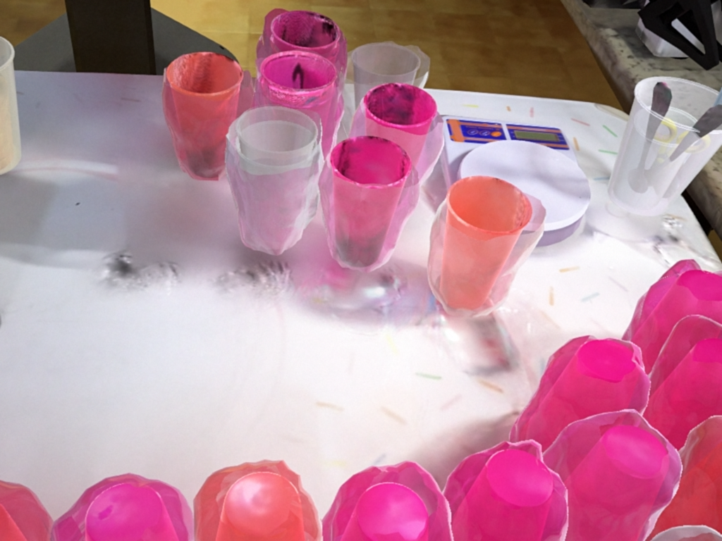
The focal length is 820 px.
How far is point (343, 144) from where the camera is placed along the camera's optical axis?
750 mm

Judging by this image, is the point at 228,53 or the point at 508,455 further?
the point at 228,53

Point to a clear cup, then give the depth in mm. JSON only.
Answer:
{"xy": [287, 137], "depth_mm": 769}

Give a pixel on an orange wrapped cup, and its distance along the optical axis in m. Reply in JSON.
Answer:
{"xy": [489, 227], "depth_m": 0.758}

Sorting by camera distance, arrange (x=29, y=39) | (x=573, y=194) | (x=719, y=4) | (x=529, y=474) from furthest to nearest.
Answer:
(x=29, y=39) > (x=719, y=4) > (x=573, y=194) > (x=529, y=474)

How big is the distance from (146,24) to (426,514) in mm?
993

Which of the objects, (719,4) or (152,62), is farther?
(152,62)

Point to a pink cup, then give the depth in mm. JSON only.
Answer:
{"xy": [373, 177], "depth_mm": 783}

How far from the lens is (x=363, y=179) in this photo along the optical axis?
2.578 feet

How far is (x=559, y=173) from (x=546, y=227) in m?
0.089

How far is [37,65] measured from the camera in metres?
1.499

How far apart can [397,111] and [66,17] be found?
38.65 inches

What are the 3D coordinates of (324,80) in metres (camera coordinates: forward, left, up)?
(0.826, 0.037, 0.192)

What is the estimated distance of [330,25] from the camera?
87.5cm

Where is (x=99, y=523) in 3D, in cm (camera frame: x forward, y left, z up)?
(46.6, 14.9, -14.5)

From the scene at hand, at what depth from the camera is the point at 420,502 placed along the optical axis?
497 millimetres

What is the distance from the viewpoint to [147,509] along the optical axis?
0.474m

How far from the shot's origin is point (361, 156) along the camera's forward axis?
30.27 inches

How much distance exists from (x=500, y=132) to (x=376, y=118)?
0.768ft

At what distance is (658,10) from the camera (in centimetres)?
78.7
